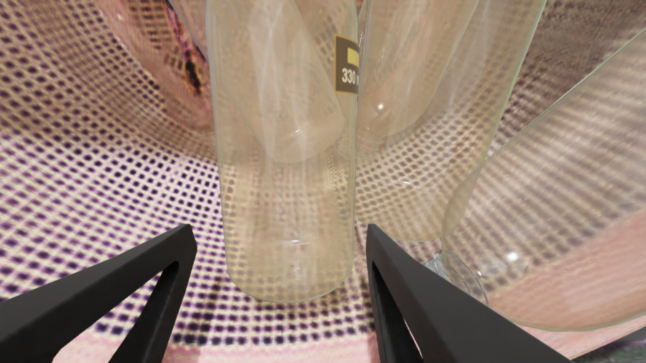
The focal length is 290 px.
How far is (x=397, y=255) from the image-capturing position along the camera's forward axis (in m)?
0.08

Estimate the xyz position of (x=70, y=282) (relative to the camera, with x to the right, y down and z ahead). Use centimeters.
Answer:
(-6.0, 2.4, 6.8)

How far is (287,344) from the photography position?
13.6 centimetres

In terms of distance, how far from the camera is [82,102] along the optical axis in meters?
0.16

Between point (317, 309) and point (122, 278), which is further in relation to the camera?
point (317, 309)

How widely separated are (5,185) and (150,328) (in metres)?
0.10

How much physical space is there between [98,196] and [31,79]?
6.8 cm

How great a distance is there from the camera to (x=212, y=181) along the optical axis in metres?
0.20

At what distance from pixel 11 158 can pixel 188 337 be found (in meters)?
0.12

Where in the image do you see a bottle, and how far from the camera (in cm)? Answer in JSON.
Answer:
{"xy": [296, 192], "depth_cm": 10.5}

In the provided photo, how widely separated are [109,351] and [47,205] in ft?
0.24

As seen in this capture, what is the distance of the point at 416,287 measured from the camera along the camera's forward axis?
2.60 inches

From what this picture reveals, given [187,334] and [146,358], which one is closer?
[146,358]

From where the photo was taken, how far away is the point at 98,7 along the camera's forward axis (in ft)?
0.59

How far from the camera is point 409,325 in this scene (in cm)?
6.6

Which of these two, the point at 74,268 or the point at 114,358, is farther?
the point at 74,268

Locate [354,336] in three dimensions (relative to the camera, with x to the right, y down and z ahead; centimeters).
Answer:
(1.5, 7.5, 13.8)

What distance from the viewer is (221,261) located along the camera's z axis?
0.16 metres
